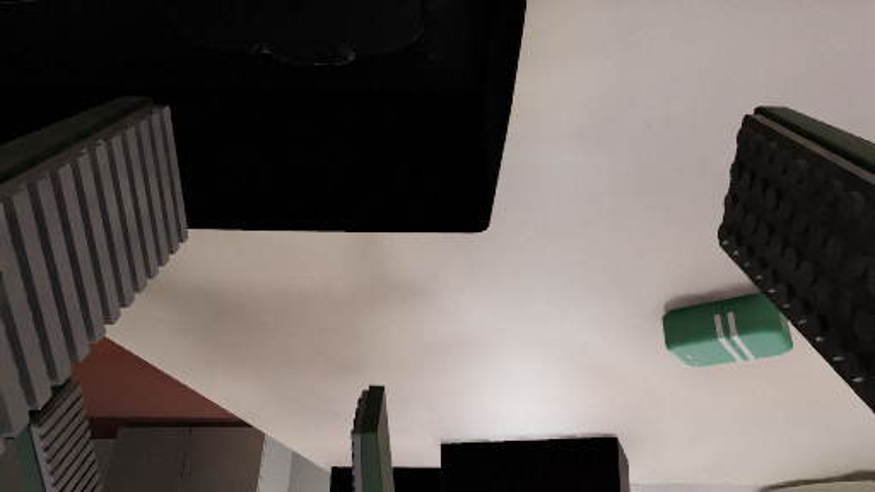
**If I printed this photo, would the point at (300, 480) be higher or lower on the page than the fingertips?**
Lower.

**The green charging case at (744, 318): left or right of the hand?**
Right.

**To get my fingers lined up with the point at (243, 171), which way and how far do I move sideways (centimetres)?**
5.7 cm to the left.

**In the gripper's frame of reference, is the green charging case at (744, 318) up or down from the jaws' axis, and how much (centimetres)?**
12.6 cm down.

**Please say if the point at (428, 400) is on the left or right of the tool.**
Left.

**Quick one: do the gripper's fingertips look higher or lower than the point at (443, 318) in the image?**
Higher.

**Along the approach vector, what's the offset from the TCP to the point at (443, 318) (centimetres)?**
Roughly 19.9 cm.

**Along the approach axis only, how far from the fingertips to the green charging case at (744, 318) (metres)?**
Roughly 0.159 m.

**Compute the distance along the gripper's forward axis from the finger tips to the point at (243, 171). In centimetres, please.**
Roughly 6.5 cm.

